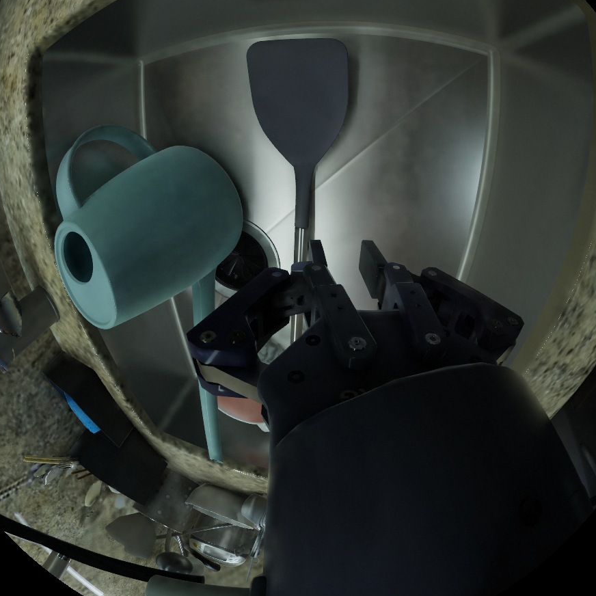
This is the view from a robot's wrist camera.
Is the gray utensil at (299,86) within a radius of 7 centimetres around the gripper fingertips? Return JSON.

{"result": false}

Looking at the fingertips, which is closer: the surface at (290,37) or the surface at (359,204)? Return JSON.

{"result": "surface at (359,204)"}

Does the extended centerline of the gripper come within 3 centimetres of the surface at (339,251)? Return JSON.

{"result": false}

